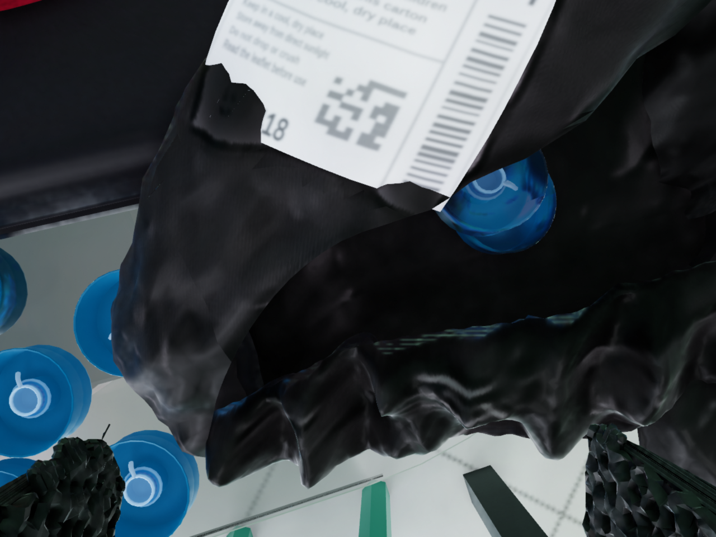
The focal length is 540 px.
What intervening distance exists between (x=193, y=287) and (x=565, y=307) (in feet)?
0.694

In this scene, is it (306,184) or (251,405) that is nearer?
(306,184)

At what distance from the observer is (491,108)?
18.4cm

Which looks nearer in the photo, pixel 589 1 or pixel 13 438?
pixel 589 1

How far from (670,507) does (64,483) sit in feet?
0.276

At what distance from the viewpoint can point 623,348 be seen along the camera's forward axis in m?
0.240

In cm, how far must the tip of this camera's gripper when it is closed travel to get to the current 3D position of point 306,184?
12.0

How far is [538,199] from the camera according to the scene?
0.871 feet

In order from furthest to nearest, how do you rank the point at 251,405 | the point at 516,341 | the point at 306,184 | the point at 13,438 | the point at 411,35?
1. the point at 13,438
2. the point at 251,405
3. the point at 516,341
4. the point at 306,184
5. the point at 411,35

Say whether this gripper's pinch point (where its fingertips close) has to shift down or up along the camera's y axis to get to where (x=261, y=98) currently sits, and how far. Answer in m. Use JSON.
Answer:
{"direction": "up", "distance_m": 0.093}

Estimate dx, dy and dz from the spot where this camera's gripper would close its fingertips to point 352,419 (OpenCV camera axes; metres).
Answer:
(-0.001, 0.039, 0.168)

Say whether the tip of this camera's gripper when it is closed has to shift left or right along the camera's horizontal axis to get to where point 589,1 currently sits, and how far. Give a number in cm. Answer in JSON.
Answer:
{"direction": "right", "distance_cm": 7.8}

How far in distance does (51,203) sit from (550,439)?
0.825ft

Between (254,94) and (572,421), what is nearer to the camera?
(254,94)

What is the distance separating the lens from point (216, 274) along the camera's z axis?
20.5 cm

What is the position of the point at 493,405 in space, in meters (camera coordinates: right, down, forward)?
(0.054, 0.055, 0.215)

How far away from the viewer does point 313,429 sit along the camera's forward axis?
24.3 centimetres

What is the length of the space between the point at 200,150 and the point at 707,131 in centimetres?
26.4

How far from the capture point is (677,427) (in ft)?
0.799

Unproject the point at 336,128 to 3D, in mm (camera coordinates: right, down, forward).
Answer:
(-7, -48, 184)

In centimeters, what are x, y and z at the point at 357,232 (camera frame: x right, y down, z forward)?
(0.0, -1.3, 19.7)

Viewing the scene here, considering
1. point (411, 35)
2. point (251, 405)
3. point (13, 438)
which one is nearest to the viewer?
point (411, 35)

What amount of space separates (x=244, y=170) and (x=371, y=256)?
0.128m

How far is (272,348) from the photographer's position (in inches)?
12.09

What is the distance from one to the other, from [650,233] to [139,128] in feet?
0.921

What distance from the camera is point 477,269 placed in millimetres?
312

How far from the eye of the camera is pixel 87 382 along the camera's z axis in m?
0.301
